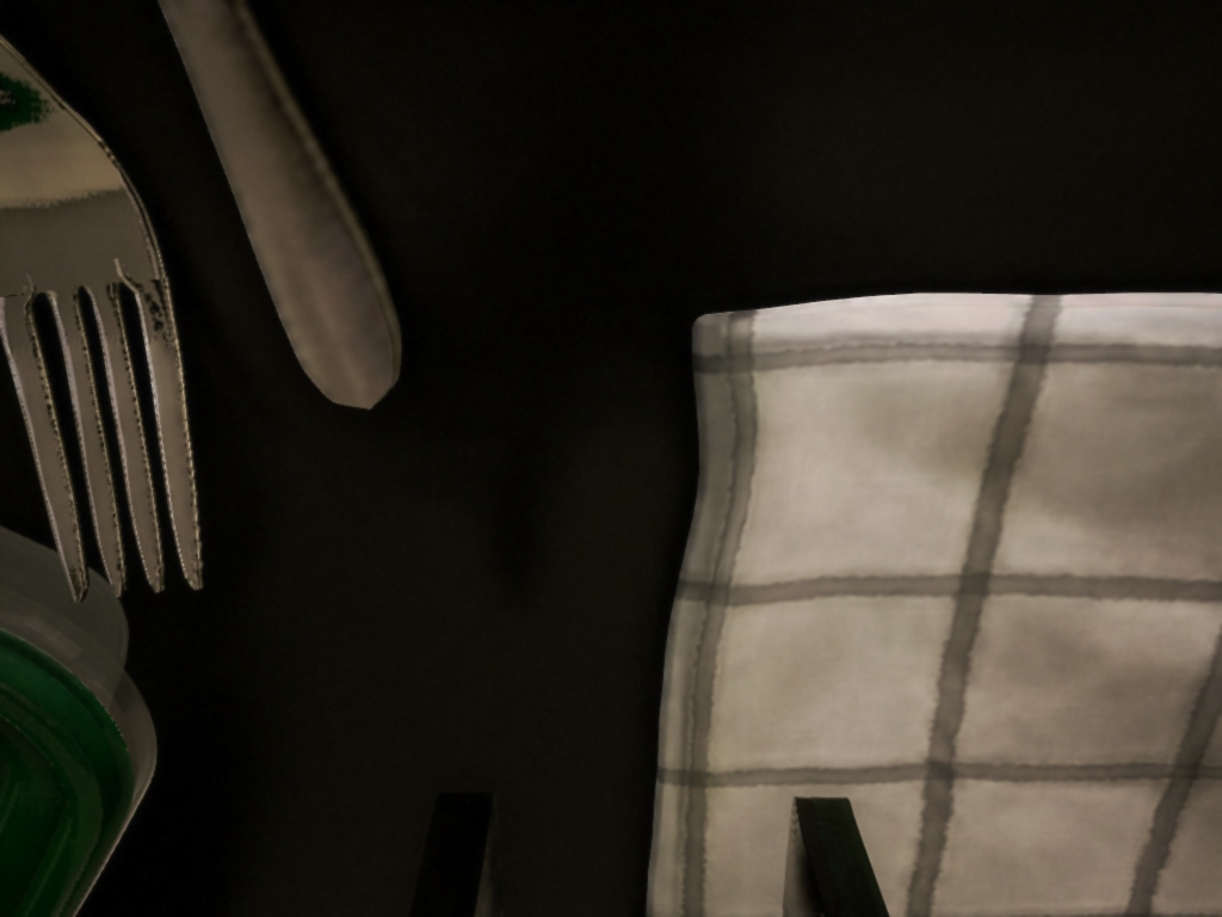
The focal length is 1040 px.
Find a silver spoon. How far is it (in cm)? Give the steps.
Pixel: (309, 283)
Opposite edges: (241, 213), (340, 175)
Span in the image = sqrt((340 - 241)^2 + (213 - 175)^2) = 106 px
True span: about 1.2 cm
Distance = focal length * true span / span in the image = 1040 * 1.2 / 106 = 11.8 cm
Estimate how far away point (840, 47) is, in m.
0.116
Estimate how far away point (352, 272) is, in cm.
12.5
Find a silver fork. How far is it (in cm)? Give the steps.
Pixel: (94, 241)
Opposite edges: (60, 88), (123, 594)
Span in the image = sqrt((123 - 60)^2 + (594 - 88)^2) = 510 px
True span: about 5.9 cm
Distance = focal length * true span / span in the image = 1040 * 5.9 / 510 = 12.0 cm
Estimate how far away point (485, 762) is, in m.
0.171
